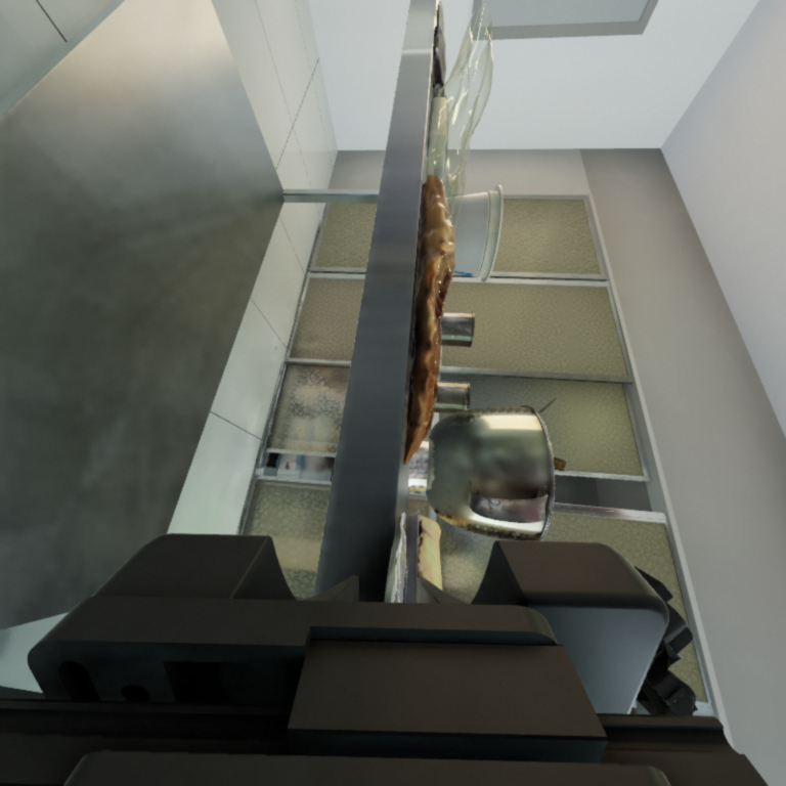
Q: Sideways distance, fingertips to the steel mixing bowl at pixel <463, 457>?
[A] left 9.8 centimetres
[B] right 9.8 centimetres
A: [B]
Q: Which way is the spot at pixel <361, 363> from the gripper, left or right?
[A] left
[B] right
A: [A]
Q: Before grasping the spot at pixel <481, 505>, should you move the gripper right?
[A] No
[B] Yes
A: [B]
Q: How far to go forward till I'm level with the steel mixing bowl?
[A] 16.8 centimetres
[B] 26.9 centimetres
A: [B]
Q: How much does the wrist need to advance for the fingertips to be even with the spot at pixel <392, 475>?
[A] 9.2 centimetres
[B] 19.3 centimetres
[C] 2.1 centimetres
[D] 4.4 centimetres
A: [D]
Q: What is the distance between the camera and the spot at pixel <361, 363>?
[A] 20.5 centimetres
[B] 10.1 centimetres
A: [A]
Q: Determine if the end effector, advanced 13 centimetres along its pointing direction, would still be short of the spot at pixel <481, 505>.
[A] Yes
[B] No
A: [A]
